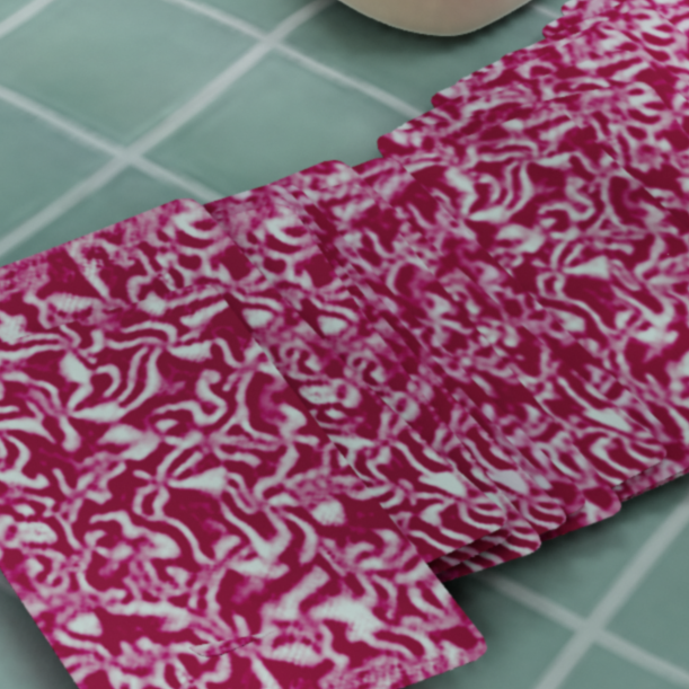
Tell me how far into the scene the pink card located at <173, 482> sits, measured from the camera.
427 mm
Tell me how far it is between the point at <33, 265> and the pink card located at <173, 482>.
53 mm
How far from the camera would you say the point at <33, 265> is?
460 mm
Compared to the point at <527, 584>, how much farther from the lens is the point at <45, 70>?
80 mm
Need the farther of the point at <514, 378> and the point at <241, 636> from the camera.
The point at <514, 378>
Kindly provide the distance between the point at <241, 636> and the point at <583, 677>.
54 mm
